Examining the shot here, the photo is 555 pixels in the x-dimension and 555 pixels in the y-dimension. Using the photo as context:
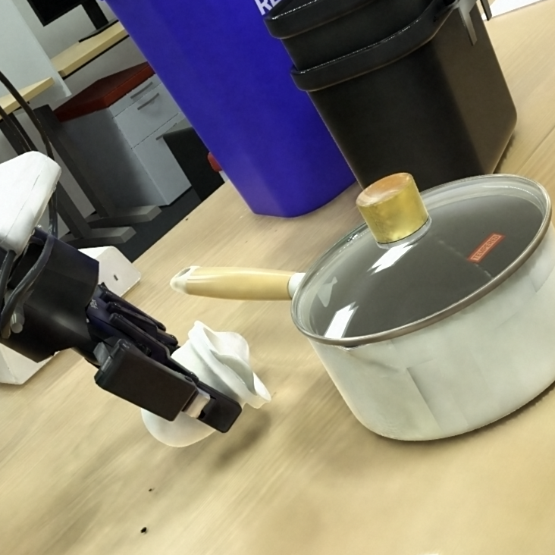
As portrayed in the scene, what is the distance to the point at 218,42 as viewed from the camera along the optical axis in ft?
2.84

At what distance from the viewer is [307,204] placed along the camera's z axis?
94.9 cm

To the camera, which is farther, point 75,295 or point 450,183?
point 450,183

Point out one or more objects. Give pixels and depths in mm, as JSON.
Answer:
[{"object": "glass pot lid", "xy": [352, 297], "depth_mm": 525}]

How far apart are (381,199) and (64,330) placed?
20.4cm

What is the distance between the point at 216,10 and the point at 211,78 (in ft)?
0.21

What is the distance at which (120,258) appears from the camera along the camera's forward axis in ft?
3.35

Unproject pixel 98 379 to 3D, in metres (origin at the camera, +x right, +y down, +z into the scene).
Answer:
(-0.103, 0.059, 0.535)

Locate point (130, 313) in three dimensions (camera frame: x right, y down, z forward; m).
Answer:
(-0.097, 0.024, 0.615)

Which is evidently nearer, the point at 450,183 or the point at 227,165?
the point at 450,183

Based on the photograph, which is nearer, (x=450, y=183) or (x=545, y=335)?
(x=545, y=335)

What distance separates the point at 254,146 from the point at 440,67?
0.837 feet

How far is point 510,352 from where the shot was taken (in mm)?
497

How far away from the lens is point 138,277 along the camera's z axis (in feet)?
3.40

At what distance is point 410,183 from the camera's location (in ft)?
1.73

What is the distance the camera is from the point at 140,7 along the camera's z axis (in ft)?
2.92

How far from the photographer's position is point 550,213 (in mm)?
510

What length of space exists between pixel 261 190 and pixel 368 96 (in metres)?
0.26
